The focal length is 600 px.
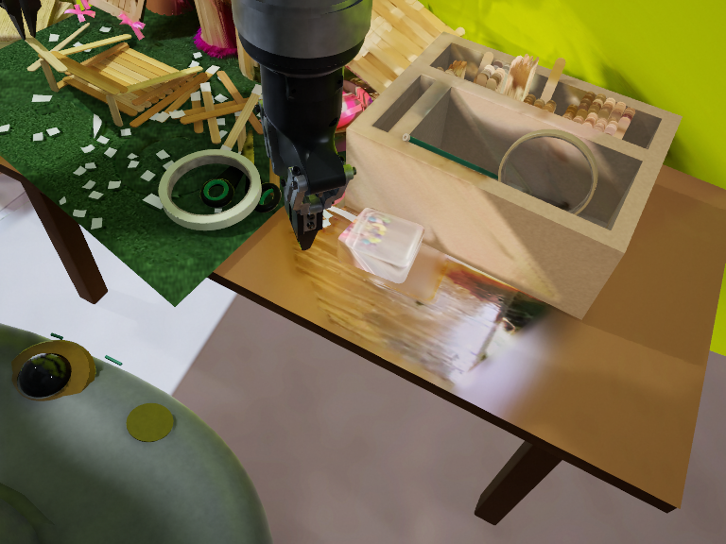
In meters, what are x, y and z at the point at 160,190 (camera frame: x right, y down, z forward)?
(-0.193, -0.078, 0.570)

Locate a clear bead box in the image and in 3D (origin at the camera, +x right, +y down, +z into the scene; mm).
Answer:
(366, 240), at (3, -29, 545)

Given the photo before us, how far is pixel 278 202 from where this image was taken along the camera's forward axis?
1.919 feet

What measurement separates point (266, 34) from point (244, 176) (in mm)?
321

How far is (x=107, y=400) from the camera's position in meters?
0.514

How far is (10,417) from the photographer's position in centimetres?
49.3

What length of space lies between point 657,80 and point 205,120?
0.471 metres

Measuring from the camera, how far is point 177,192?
0.587 m

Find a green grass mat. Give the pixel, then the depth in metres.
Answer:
(143, 242), 0.547 metres

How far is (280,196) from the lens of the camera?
0.589 m

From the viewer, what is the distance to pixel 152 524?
455mm

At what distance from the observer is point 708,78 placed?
0.565 m

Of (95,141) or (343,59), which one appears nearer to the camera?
(343,59)

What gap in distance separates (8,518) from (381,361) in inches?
11.46

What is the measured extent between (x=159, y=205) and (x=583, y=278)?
393 mm

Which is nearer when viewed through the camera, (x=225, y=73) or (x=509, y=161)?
(x=509, y=161)

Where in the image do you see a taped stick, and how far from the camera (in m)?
[236, 132], 0.640 m

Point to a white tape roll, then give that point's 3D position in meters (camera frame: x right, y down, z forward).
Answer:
(254,189), at (-0.104, -0.079, 0.573)

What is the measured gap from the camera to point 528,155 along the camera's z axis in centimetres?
58.4

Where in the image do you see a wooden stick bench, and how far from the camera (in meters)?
(123, 82), 0.673 meters

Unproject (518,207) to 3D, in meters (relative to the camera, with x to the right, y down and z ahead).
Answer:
(0.126, -0.052, 0.483)

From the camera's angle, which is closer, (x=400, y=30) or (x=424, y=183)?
(x=424, y=183)
